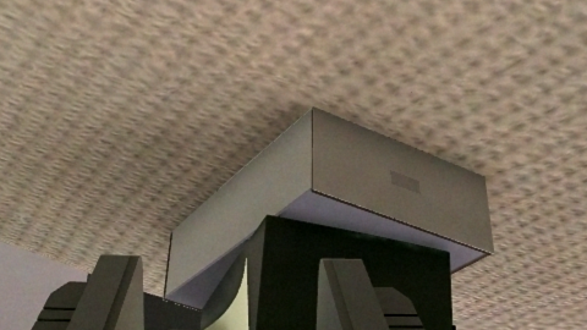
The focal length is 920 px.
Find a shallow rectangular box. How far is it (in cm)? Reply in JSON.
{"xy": [422, 205], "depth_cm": 38.2}
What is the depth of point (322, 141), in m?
0.370
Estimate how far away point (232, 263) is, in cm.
41.2
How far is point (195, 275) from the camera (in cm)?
42.9
